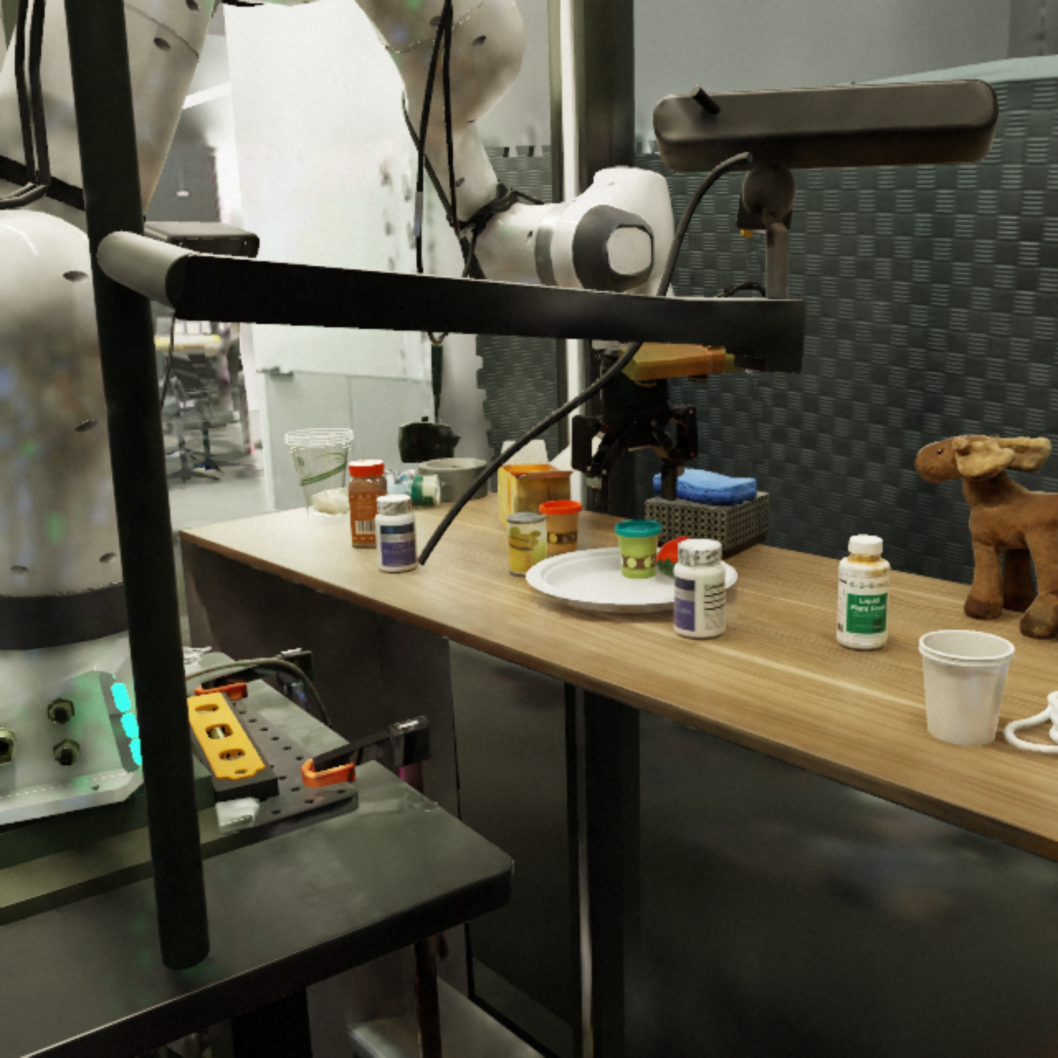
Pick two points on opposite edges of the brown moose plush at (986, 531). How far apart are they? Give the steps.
True span ≈ 16.8 cm
Endpoints: (986, 436), (986, 619)
Apparent span = 619 − 436 = 183 px
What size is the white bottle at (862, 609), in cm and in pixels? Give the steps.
True span ≈ 8.3 cm
Endpoints: (860, 651), (865, 555)
Apparent span = √((865 − 860)² + (651 − 555)²) = 96 px
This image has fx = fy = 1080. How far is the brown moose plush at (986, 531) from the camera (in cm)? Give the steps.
Depth = focal length × true span / apparent span = 1080 × 16.8 / 183 = 99.1 cm
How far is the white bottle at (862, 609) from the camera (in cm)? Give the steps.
Depth = focal length × true span / apparent span = 1080 × 8.3 / 96 = 93.4 cm
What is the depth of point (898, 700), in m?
0.82
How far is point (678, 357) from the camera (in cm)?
104.7
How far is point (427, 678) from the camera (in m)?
1.76
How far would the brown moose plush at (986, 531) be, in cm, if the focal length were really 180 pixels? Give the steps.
Depth = focal length × true span / apparent span = 180 × 16.8 / 183 = 16.5 cm
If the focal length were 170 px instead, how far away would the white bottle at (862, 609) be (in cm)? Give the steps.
Depth = focal length × true span / apparent span = 170 × 8.3 / 96 = 14.7 cm
